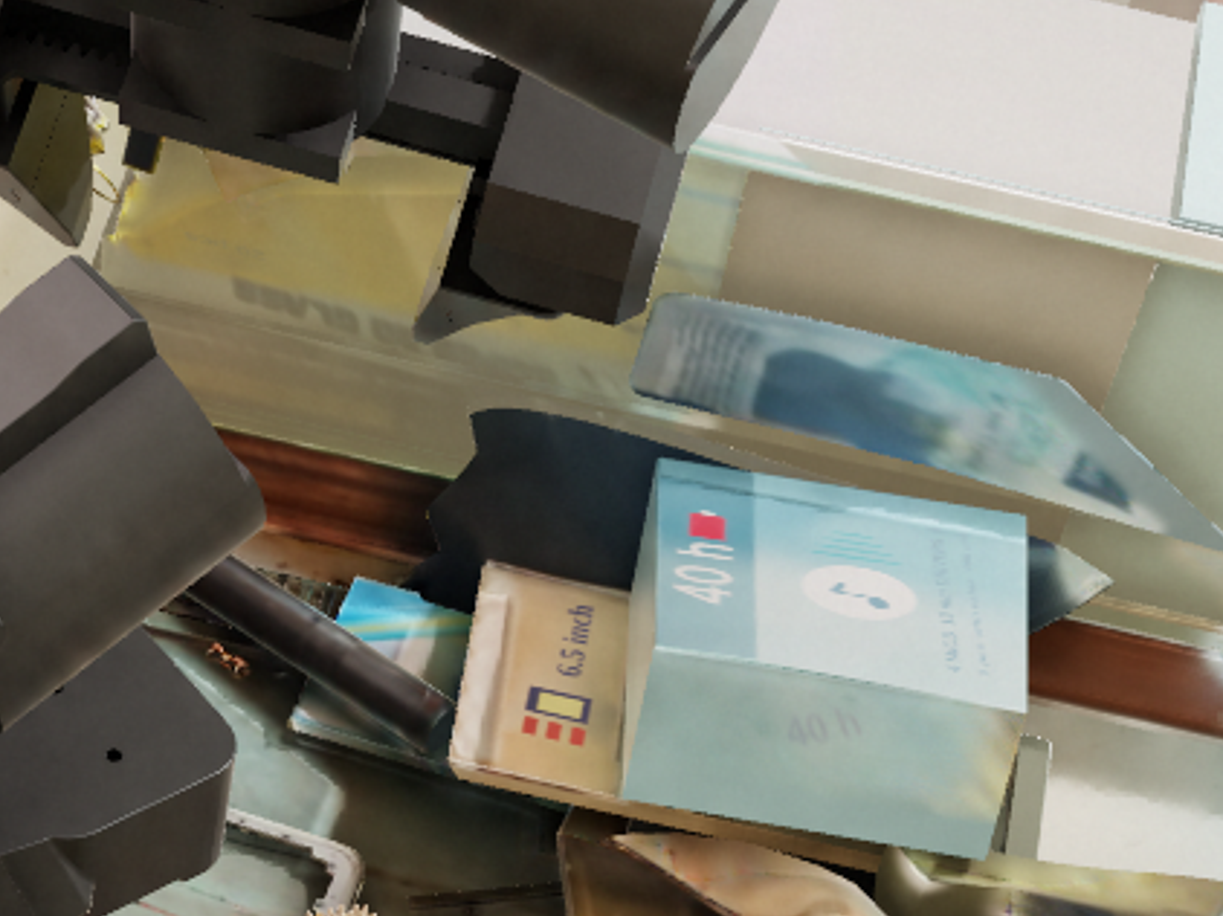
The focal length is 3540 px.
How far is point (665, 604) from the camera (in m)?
0.85
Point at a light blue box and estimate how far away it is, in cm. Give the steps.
Position in the image: (870, 697)
Endpoints: (629, 625), (1025, 691)
Span in pixels = √((1025 - 629)² + (691 - 625)²) = 401 px
Actual span ≈ 10.2 cm
Depth = focal length × actual span / span in pixels = 3540 × 10.2 / 401 = 90.0 cm
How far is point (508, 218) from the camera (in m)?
0.75
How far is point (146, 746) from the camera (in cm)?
67.9
